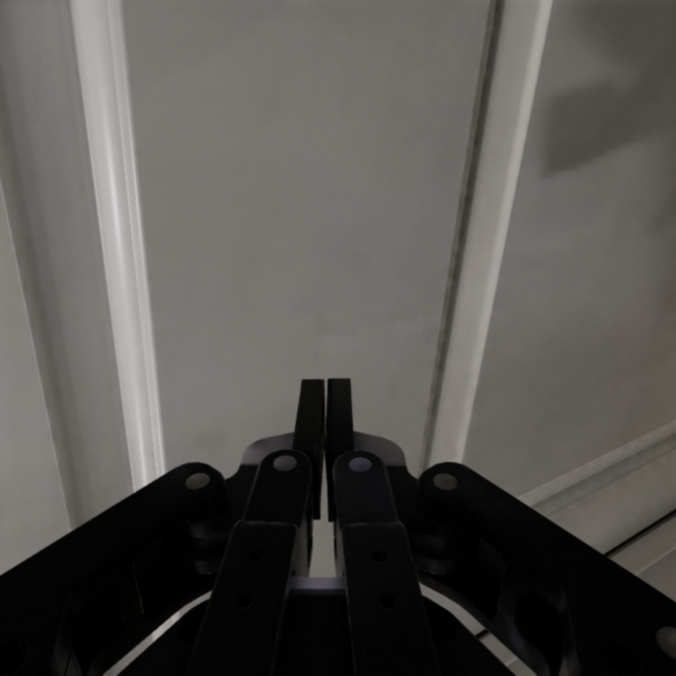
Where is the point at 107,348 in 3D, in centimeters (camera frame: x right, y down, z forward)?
(-10.4, 0.5, 25.1)

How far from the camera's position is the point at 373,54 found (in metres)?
0.250

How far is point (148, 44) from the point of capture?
0.662 ft

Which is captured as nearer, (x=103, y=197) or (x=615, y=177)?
(x=103, y=197)

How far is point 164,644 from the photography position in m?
0.088

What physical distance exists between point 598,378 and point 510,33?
0.317 meters

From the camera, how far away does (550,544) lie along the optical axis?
102 mm

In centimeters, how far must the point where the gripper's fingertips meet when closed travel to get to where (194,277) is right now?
11.0

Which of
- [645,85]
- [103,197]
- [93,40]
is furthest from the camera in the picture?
[645,85]

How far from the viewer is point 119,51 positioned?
0.199 meters

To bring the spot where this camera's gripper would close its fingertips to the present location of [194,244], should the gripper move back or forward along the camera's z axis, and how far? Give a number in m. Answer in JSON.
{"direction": "forward", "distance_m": 0.072}

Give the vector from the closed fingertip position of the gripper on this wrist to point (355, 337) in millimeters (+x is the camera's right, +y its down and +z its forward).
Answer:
(13, -21, 145)

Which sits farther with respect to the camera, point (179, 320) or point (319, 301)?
point (319, 301)

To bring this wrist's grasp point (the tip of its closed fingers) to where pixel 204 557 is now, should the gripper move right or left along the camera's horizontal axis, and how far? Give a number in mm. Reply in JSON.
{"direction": "left", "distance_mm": 25}

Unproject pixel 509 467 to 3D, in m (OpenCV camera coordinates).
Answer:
(0.147, 0.112, 0.477)

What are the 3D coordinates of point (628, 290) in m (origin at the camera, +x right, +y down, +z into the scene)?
(0.242, -0.040, 0.463)

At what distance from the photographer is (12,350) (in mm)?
223

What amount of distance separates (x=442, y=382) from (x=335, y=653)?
1.033 feet

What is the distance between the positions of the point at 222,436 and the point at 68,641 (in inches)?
7.92

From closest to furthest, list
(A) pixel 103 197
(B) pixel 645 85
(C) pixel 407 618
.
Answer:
1. (C) pixel 407 618
2. (A) pixel 103 197
3. (B) pixel 645 85

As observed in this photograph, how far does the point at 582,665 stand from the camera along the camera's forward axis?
82 millimetres

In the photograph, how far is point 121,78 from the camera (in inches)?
7.99

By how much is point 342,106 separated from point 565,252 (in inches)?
8.61

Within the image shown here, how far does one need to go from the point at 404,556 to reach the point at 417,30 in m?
0.244

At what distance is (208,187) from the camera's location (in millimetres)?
235

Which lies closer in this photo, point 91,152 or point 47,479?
point 91,152

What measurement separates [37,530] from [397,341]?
211 mm
